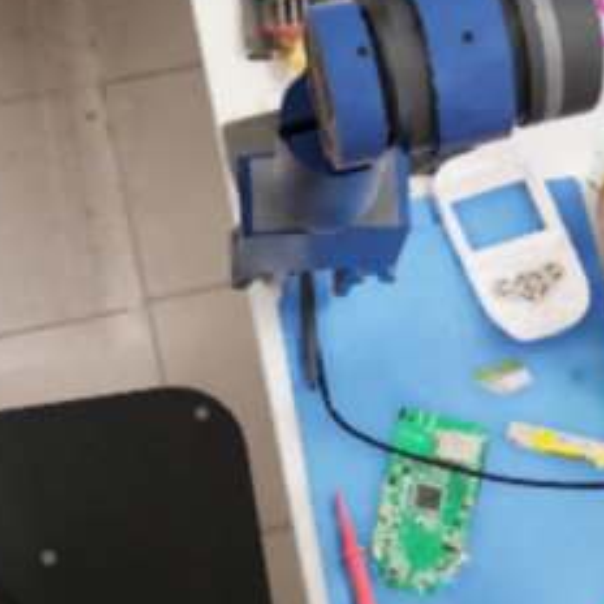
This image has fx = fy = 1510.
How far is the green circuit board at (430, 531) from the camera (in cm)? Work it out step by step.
Real size ≈ 5.5 cm
Opposite edges: (374, 519), (468, 540)
Apparent size = √((468 - 374)² + (540 - 519)²) = 96 px
Distance from the camera = focal length · real size / apparent size = 1510 · 5.5 / 96 = 86.5 cm
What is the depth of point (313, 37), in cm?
56.5
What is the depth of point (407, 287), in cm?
92.8
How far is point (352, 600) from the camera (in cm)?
86.1
